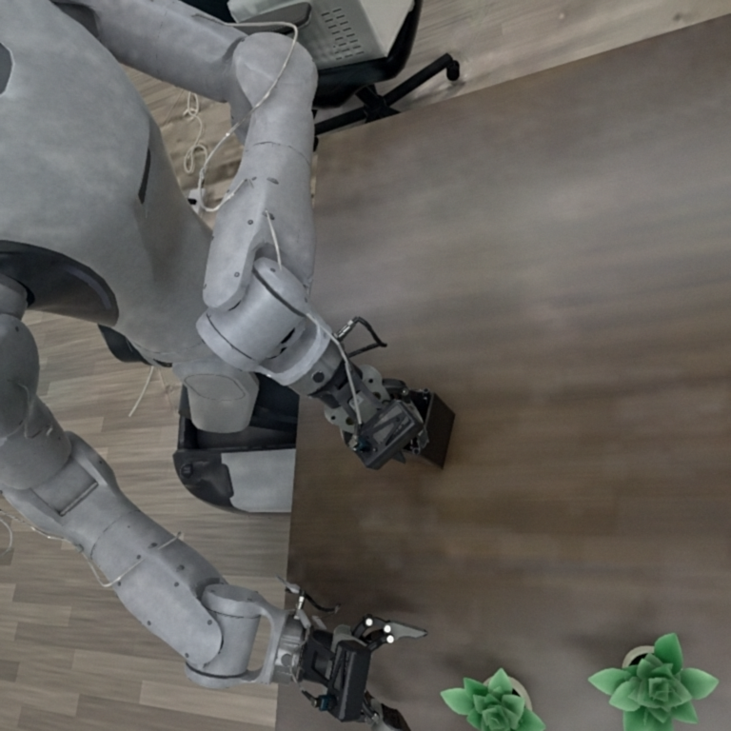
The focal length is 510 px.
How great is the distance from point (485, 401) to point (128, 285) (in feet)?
1.663

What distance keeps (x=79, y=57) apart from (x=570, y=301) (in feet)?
2.213

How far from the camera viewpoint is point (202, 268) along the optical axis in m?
0.728

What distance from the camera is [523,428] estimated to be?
28.64 inches

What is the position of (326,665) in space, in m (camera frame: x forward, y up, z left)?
(0.601, -0.354, 0.045)

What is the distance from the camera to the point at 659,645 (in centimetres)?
53.6

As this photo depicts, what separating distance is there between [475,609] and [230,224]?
568 millimetres

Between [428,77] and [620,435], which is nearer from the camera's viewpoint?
[620,435]

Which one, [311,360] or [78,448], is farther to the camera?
[78,448]

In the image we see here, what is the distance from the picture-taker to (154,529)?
671 mm

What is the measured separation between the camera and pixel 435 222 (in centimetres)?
90.1

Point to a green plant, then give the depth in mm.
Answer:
(507, 706), 576 mm

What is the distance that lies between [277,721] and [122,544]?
1.137ft

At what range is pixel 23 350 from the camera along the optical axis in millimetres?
479

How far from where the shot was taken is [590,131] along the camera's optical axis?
2.756ft

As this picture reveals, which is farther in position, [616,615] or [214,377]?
[214,377]

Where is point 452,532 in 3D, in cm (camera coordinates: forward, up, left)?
(71.9, -23.5, -12.3)

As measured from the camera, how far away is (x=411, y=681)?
677 millimetres
